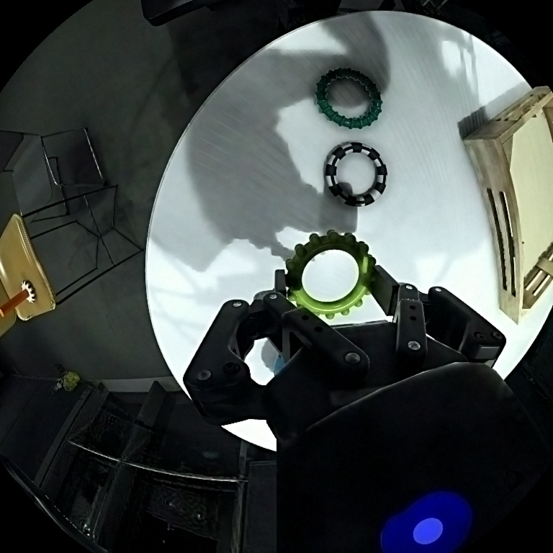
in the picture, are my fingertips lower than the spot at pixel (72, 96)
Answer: Yes.
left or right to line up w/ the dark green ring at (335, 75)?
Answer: Right, judging by the image.
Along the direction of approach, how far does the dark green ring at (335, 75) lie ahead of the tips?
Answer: About 4.5 centimetres along the axis.
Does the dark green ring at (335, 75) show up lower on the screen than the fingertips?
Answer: No.
